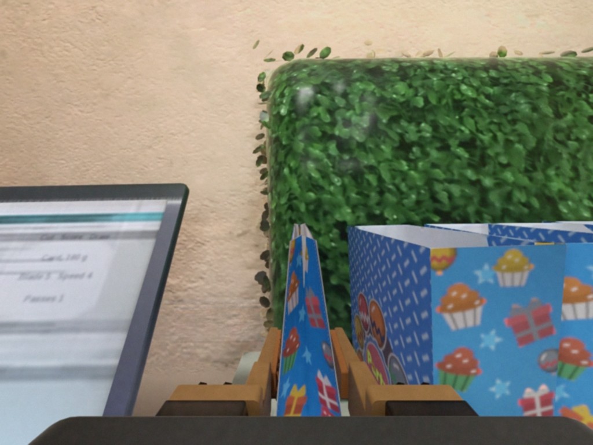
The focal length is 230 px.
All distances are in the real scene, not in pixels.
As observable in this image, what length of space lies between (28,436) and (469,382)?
171 millimetres

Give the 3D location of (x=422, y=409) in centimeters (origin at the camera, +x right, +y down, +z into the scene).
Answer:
(3.4, 5.1, 6.3)

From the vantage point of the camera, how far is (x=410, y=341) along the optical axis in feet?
0.35

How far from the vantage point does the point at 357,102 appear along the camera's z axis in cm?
24.5

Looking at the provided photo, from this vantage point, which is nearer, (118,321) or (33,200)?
(118,321)

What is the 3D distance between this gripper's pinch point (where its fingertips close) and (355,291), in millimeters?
80

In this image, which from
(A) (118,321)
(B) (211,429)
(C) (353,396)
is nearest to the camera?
(B) (211,429)

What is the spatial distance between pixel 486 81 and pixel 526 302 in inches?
10.38

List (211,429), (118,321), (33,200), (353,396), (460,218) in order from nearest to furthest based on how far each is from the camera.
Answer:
(211,429), (353,396), (118,321), (33,200), (460,218)

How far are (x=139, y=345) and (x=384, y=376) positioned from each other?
135 mm

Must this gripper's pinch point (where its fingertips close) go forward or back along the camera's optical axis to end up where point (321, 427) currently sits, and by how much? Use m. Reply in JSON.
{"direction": "back", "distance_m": 0.077}

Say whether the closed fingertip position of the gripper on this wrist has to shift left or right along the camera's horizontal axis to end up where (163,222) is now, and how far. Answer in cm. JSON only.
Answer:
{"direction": "left", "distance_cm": 8.3}

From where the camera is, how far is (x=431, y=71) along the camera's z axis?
25.2cm

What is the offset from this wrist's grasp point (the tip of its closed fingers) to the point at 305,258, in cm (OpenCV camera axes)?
(-0.1, -5.0, -2.5)

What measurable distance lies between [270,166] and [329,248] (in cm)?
11.6

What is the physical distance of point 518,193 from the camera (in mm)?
236

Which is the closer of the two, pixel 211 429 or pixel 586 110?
pixel 211 429

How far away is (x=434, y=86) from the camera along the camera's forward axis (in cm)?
24.5

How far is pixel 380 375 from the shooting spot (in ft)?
0.49

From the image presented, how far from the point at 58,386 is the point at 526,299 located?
193 millimetres

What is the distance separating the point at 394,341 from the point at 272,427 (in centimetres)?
9.2

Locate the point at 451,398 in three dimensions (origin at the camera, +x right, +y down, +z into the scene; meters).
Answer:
(0.045, 0.051, 0.067)

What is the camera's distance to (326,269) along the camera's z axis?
0.24m

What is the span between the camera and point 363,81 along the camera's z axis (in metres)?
0.25

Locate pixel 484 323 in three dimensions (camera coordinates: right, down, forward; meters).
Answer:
(0.073, 0.039, 0.090)

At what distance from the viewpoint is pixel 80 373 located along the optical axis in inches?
3.89
